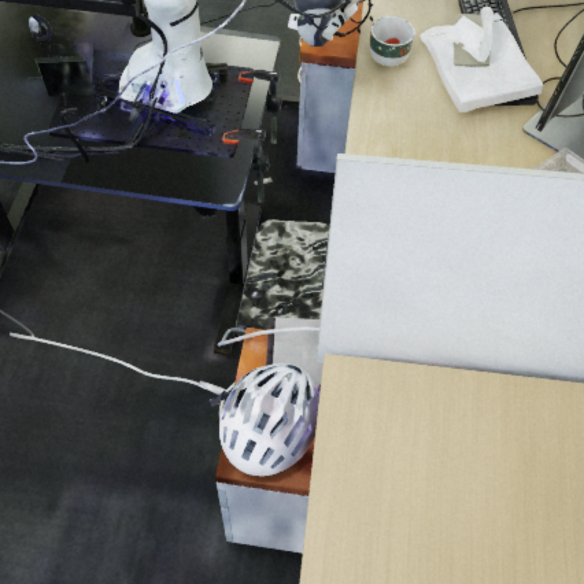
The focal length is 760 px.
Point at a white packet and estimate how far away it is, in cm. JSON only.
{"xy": [465, 69], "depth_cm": 205.4}
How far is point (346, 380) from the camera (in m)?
1.572
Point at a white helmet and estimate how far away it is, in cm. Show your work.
Location: (257, 433)
Opposite edges: (246, 373), (292, 464)
Apparent span = sqrt((292 - 246)^2 + (464 - 373)^2) = 102 px
Physical span ≈ 21.9 cm
Distance = focal length * physical span / apparent span = 760 * 21.9 / 102 = 163.2 cm
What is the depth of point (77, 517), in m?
2.138
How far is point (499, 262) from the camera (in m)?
1.306
